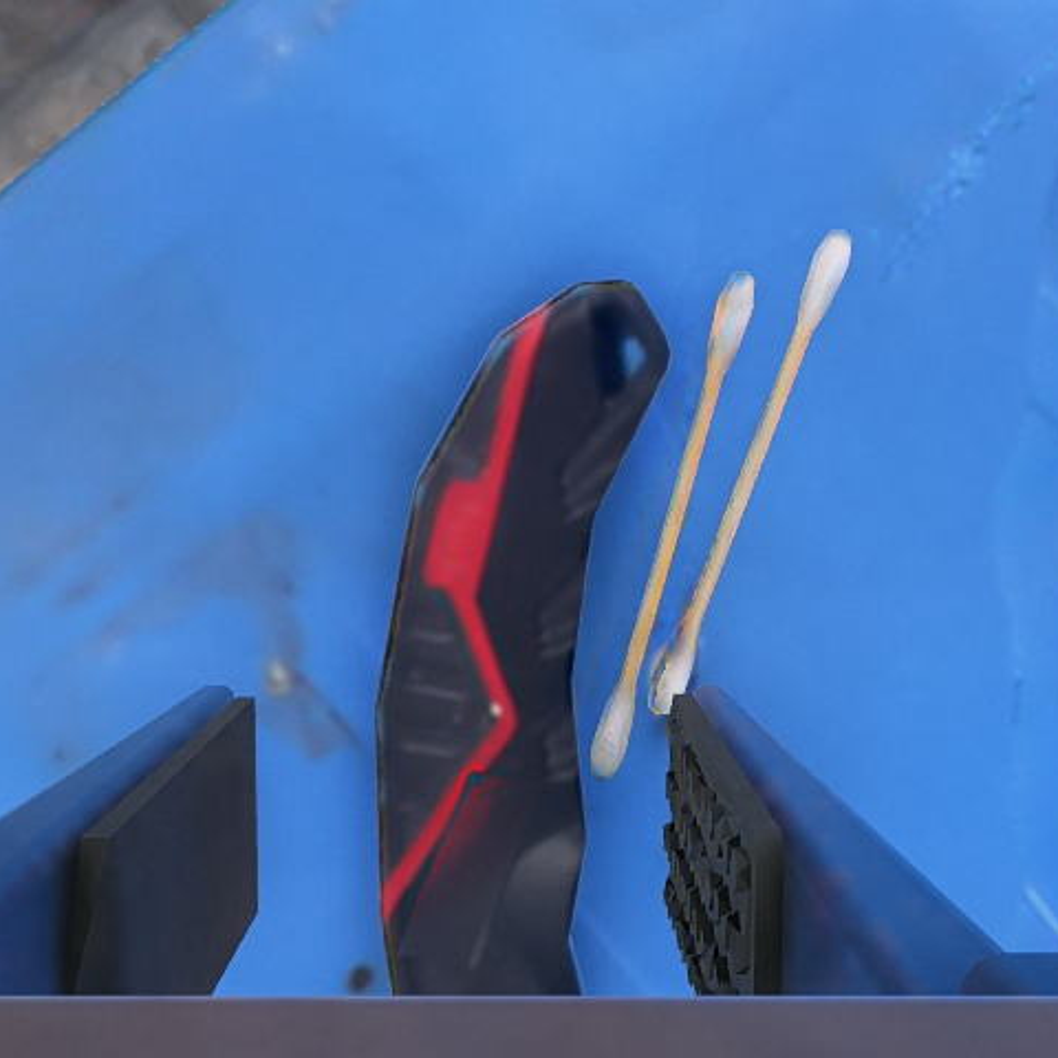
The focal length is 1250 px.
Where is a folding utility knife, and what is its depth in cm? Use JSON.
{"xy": [547, 384], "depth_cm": 15.0}
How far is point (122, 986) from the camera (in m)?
0.092
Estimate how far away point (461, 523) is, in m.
0.149
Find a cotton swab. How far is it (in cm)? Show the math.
Position in the image: (620, 724)
Edges: (600, 780), (744, 271)
Span in pixels = sqrt((744 - 600)**2 + (780 - 271)**2) = 529 px
Physical span ~ 7.2 cm
Distance = focal length * physical span / span in pixels = 1250 * 7.2 / 529 = 17.0 cm
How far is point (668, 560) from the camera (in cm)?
17.2
